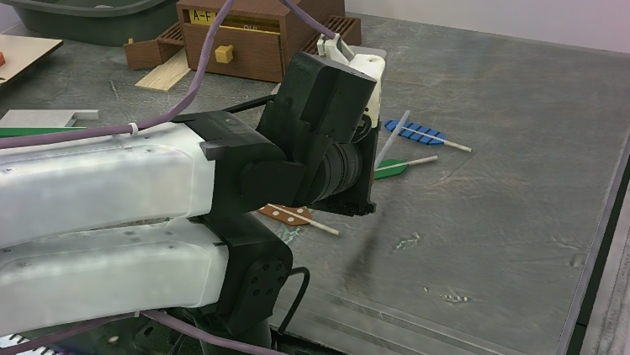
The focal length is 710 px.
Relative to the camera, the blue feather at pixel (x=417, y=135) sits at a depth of 36.9 inches.
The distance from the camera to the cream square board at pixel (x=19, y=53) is 45.1 inches.
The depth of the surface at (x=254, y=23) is 42.2 inches.
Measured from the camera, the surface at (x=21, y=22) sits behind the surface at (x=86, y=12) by 7.0 inches.
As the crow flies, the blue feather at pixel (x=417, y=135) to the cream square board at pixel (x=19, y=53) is 26.1 inches.
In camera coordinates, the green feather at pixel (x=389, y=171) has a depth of 34.5 inches.
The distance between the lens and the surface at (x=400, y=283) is 28.7 inches.
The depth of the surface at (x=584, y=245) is 29.7 inches.
